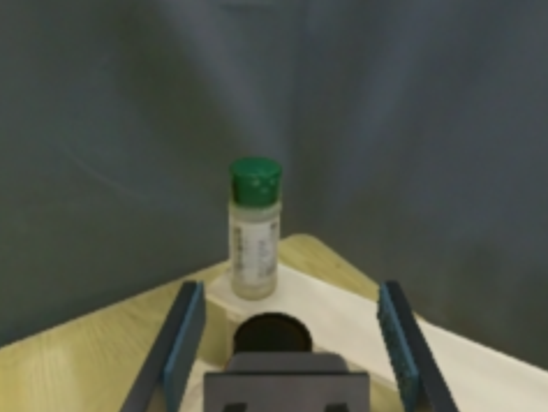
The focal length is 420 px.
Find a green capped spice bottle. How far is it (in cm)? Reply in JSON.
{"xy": [255, 227], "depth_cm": 27.6}
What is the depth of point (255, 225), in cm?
27.5
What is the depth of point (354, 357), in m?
0.265
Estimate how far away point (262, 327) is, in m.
0.230
